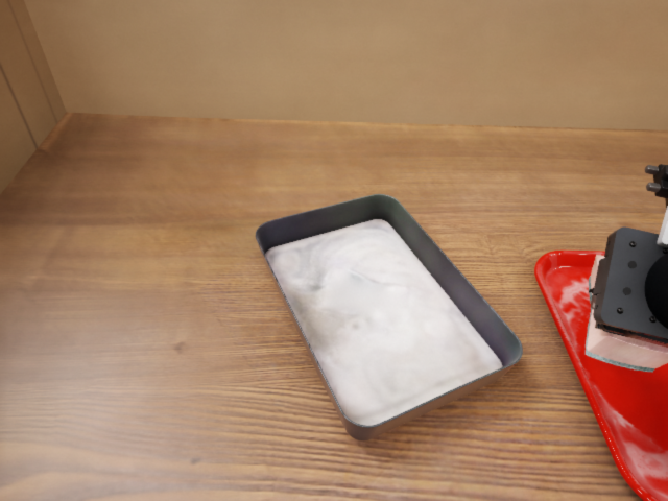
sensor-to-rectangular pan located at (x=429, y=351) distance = 468 millimeters
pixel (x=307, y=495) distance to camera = 374 millimeters
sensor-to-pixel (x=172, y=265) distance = 547 millimeters
